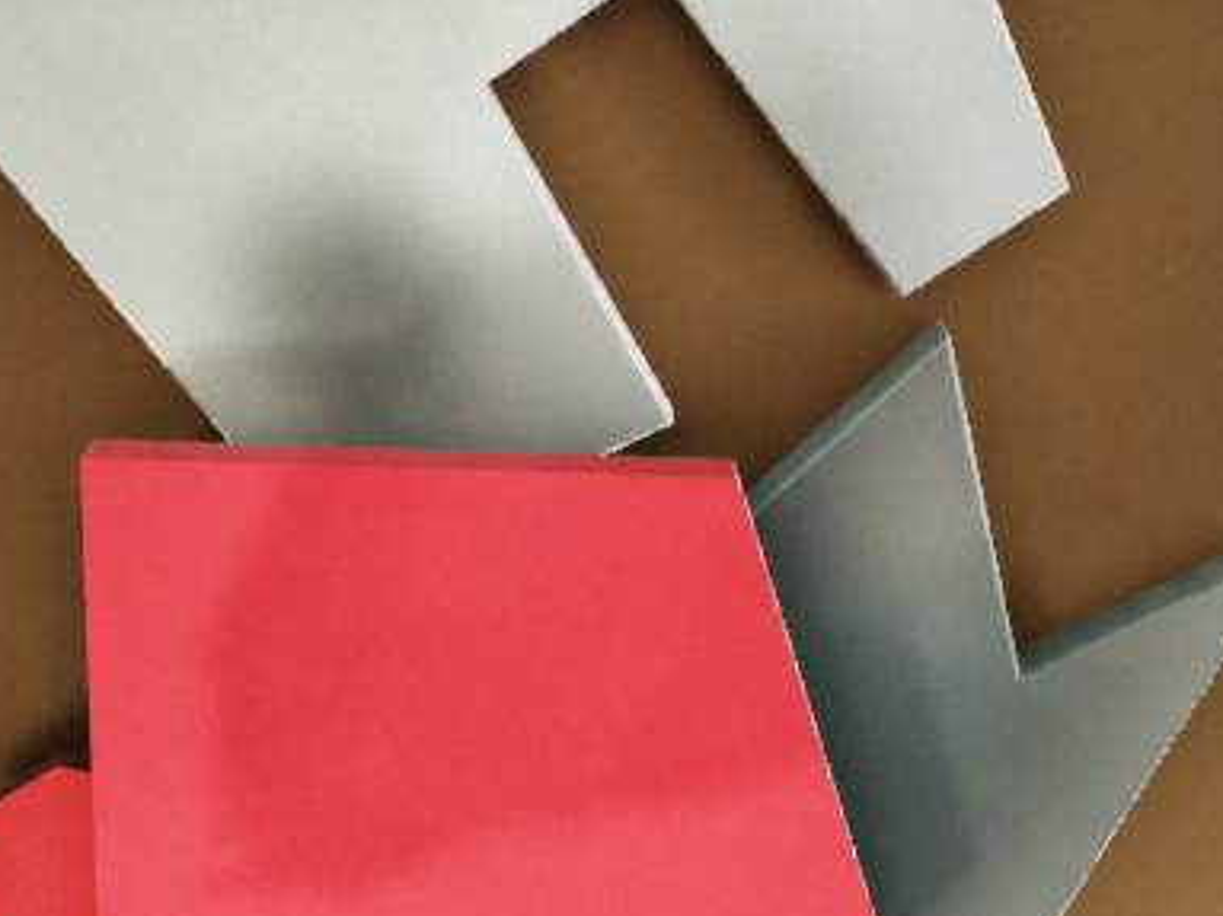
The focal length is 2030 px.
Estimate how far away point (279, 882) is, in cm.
11.5
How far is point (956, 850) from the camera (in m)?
0.124
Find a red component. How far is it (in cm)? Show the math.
Position in the image: (429, 904)
Edges: (92, 791), (836, 791)
Apparent span = 836 − 92 = 744 px
True span ≈ 4.1 cm
Depth = focal length × true span / apparent span = 2030 × 4.1 / 744 = 11.2 cm
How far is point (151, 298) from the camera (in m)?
0.108
